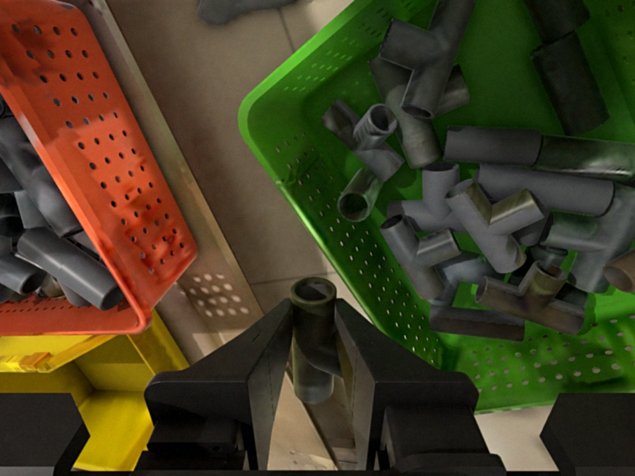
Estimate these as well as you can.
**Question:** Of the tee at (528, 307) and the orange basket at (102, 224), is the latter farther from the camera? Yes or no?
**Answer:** no

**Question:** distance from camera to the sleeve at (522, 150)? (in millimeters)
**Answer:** Maybe 219 mm.

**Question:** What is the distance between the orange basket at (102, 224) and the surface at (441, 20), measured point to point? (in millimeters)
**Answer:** 226 mm or so.

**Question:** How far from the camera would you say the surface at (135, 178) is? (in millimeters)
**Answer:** I'd estimate 237 mm.

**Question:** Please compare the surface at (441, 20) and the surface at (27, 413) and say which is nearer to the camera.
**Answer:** The surface at (27, 413) is closer.

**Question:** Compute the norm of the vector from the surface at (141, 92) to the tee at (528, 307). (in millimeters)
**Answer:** roughly 301 mm

